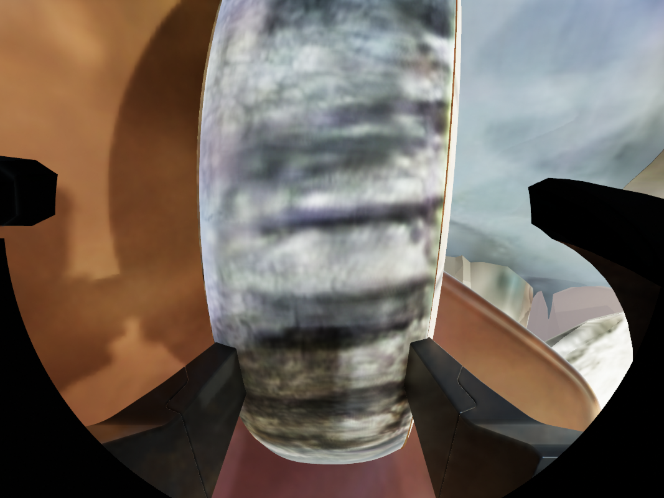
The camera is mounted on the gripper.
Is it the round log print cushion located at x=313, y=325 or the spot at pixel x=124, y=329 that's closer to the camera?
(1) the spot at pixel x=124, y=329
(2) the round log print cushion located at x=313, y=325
(2)
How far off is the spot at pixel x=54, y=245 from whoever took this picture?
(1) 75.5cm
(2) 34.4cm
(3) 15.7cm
(3)
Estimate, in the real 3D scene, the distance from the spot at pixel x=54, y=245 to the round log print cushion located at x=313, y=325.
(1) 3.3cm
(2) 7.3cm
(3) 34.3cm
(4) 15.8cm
(4)
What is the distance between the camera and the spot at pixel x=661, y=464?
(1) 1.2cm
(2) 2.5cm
(1)
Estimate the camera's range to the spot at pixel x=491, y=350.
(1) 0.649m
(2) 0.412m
(2)
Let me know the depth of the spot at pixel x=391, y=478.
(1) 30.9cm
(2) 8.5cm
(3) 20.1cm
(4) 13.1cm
(1)
